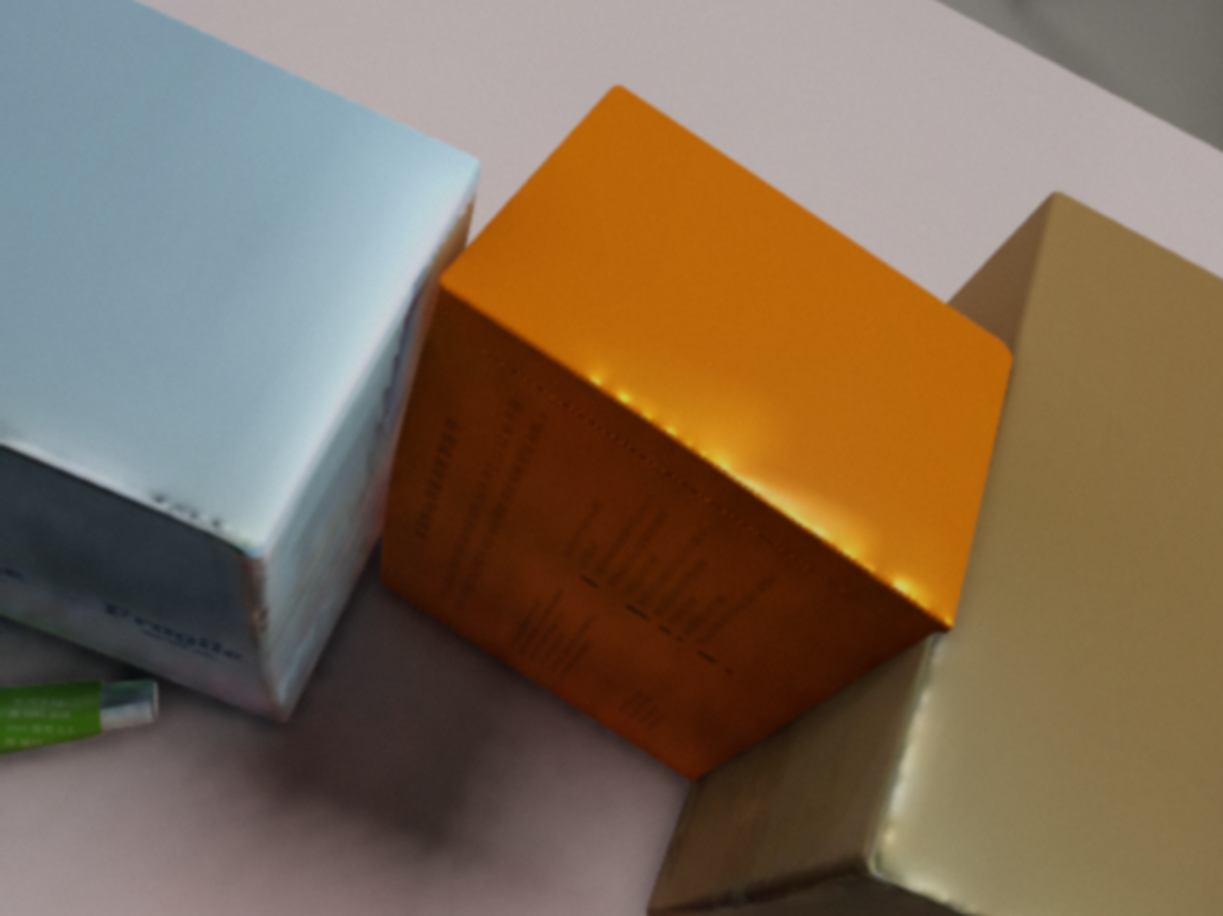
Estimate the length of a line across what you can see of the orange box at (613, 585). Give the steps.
True span: about 20.2 cm
Edges: (397, 443), (804, 711)
Apparent span = sqrt((804 - 397)^2 + (711 - 443)^2) = 487 px
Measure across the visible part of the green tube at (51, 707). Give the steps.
True span: about 2.8 cm
Edges: (49, 683), (54, 744)
Apparent span = sqrt((54 - 49)^2 + (744 - 683)^2) = 61 px
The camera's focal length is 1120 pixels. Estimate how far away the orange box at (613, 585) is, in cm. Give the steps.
Distance from the camera = focal length * true span / apparent span = 1120 * 20.2 / 487 = 46.5 cm
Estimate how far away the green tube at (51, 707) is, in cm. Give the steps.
Distance from the camera = focal length * true span / apparent span = 1120 * 2.8 / 61 = 51.4 cm
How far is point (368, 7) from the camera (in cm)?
75.4
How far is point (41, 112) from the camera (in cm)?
35.3
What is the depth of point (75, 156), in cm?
35.1
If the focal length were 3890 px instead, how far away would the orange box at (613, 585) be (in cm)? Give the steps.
Distance from the camera = focal length * true span / apparent span = 3890 * 20.2 / 487 = 161.4 cm
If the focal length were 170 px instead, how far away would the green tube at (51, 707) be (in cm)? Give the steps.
Distance from the camera = focal length * true span / apparent span = 170 * 2.8 / 61 = 7.8 cm
